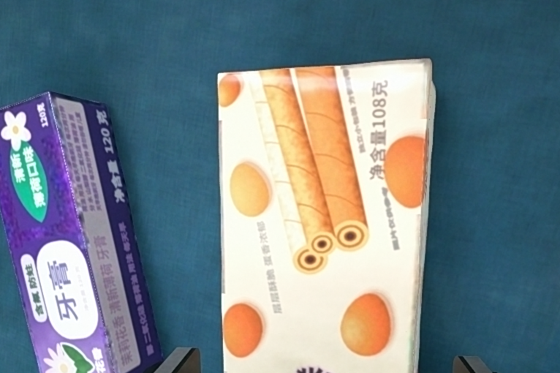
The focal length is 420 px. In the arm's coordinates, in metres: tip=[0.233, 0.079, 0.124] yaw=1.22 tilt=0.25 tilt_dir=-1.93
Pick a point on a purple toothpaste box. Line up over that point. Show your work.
Purple toothpaste box: at (107, 292)
Going straight down, the gripper lands at: (345, 337)
Gap right in the image ≈ -0.141 m
Gap up in the image ≈ 0.003 m
Image right, in the arm's axes = (cos(yaw), sin(yaw)) = (cos(1.22), sin(1.22)) = (0.344, 0.939)
Image up, in the arm's axes = (-sin(yaw), cos(yaw)) = (-0.939, 0.344)
Move = gap right × image right + gap up × image up = -0.141 × (0.344, 0.939) + 0.003 × (-0.939, 0.344) = (-0.051, -0.131) m
Goal = tip + move = (0.233, 0.079) + (-0.051, -0.131) = (0.182, -0.052) m
Length of the move = √((-0.051)² + (-0.131)²) = 0.141 m
Already lined up (within 0.02 m)? 0.141 ≥ 0.02, so no
